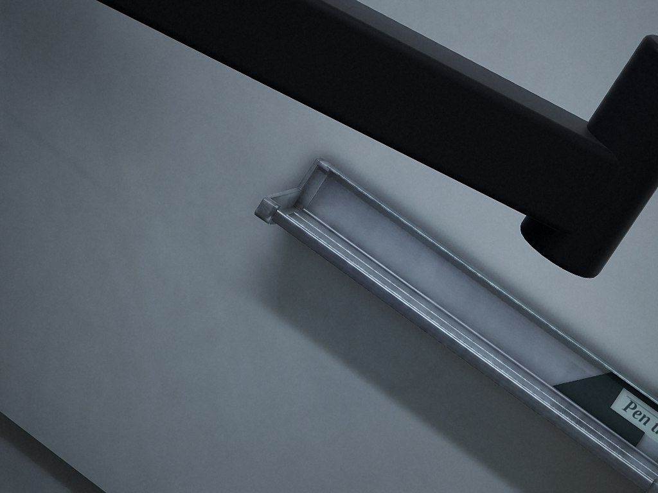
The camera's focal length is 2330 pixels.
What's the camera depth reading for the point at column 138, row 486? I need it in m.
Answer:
1.56 m
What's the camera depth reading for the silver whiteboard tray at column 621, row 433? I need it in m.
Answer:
1.44 m
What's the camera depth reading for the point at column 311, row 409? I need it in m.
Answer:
1.51 m
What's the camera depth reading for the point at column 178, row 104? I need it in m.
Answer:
1.51 m
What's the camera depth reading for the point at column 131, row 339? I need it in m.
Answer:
1.54 m
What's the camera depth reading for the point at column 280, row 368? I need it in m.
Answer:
1.51 m
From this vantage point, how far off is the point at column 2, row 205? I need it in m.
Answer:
1.56 m
